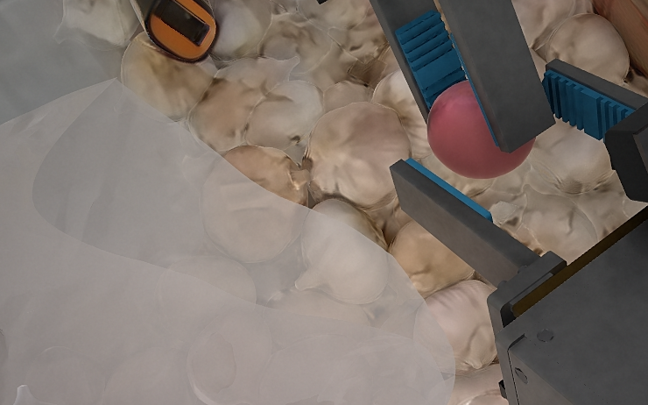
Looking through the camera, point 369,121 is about 0.488 m away.
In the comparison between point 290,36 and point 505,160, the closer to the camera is point 505,160.
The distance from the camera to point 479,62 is 0.298 m.
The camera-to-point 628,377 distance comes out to 0.215 m.
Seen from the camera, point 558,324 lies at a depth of 0.233 m.
